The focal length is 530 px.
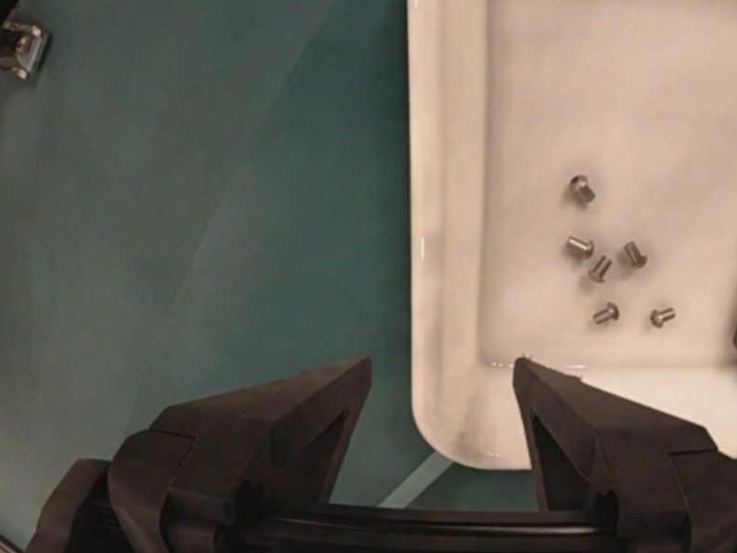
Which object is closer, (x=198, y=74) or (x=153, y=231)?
(x=198, y=74)

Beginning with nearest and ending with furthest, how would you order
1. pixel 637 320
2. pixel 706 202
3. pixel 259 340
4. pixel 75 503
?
1. pixel 75 503
2. pixel 706 202
3. pixel 637 320
4. pixel 259 340

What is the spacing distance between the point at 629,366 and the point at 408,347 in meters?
0.099

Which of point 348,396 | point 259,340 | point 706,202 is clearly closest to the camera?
point 348,396

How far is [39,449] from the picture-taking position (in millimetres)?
298

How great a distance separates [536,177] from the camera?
18.6 cm

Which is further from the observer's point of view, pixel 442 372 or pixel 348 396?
pixel 442 372

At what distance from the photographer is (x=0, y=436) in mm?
302

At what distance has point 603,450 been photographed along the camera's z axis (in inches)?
3.28

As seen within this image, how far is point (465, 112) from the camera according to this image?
159 mm

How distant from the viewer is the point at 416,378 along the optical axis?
180 mm

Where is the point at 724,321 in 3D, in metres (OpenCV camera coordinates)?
(0.157, 0.019, 0.195)

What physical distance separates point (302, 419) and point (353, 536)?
0.033 m

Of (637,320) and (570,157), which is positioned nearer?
(570,157)

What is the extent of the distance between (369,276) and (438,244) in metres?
0.059

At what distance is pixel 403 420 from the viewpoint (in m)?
0.240

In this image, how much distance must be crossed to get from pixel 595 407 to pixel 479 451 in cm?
9.6

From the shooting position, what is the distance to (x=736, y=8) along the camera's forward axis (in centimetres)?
14.4

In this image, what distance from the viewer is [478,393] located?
0.681 feet

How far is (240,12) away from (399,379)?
0.167 m

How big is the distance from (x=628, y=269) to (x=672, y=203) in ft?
0.108

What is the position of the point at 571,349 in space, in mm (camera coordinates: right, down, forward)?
(87, 31, 212)

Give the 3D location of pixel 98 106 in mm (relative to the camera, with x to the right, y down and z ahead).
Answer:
(-117, -74, 199)
